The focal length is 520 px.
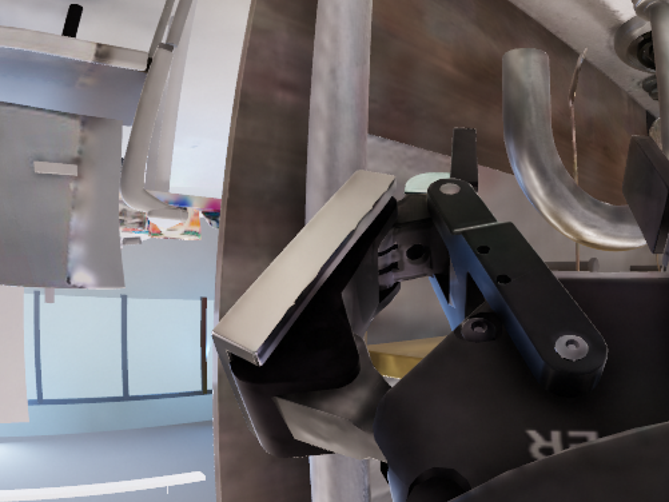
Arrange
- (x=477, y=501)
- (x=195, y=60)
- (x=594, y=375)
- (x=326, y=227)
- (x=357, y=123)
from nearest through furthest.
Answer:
(x=477, y=501) → (x=594, y=375) → (x=326, y=227) → (x=357, y=123) → (x=195, y=60)

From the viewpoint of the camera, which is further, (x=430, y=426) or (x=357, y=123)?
(x=357, y=123)

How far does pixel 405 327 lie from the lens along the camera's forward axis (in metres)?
0.237

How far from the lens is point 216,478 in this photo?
0.206 metres

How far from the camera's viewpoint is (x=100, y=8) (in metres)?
1.453

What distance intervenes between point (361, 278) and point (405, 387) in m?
0.033

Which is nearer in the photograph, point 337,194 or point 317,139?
point 337,194

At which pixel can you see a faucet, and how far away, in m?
[573, 215], 0.177 m

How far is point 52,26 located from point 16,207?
1329 millimetres

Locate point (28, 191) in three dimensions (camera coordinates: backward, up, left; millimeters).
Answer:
(-621, 69, 415)

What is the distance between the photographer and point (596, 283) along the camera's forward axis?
0.088 metres

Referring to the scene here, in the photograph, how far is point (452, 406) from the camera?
73 mm

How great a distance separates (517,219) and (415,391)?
0.245 meters

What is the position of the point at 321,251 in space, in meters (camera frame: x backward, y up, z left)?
(-0.097, 0.000, 0.002)

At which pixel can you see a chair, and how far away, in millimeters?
(16, 182), 616 millimeters

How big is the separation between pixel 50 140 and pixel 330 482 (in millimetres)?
651

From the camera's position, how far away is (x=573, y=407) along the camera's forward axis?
68mm

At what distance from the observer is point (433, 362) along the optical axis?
0.081 m

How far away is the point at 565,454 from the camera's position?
44mm
